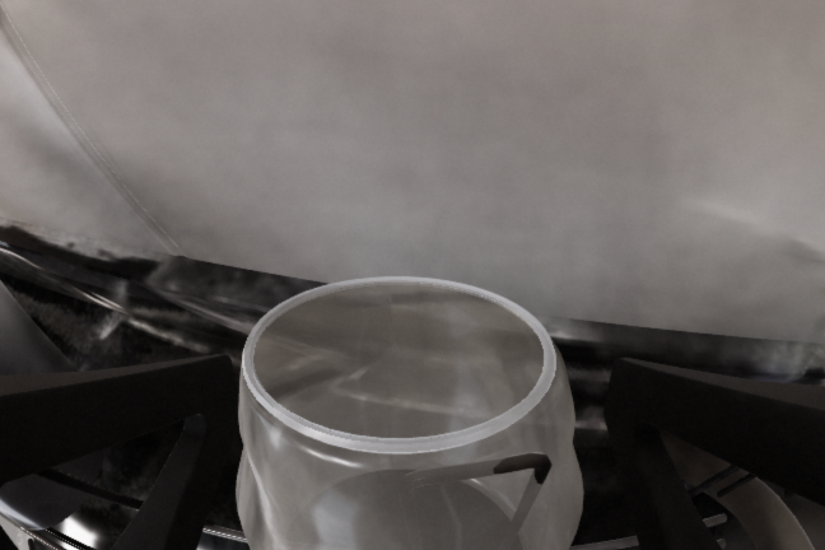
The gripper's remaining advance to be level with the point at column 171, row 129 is 1.4 cm.
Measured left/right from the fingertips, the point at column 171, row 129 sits 5.8 cm to the left.
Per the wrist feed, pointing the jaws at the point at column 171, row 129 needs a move up.
